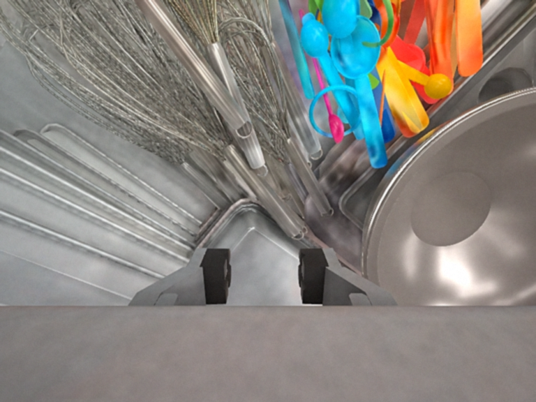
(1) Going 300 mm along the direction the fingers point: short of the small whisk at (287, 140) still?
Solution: No
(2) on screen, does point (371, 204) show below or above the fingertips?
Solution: Above
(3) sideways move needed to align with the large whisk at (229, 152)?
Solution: Left by 32 mm
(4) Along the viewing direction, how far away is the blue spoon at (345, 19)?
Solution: 202 mm
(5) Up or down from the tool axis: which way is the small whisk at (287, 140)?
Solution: Up
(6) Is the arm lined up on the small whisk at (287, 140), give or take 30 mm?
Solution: No
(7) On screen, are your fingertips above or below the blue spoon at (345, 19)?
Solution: Below
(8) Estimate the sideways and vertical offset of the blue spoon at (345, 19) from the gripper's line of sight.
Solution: Right by 60 mm; up by 129 mm
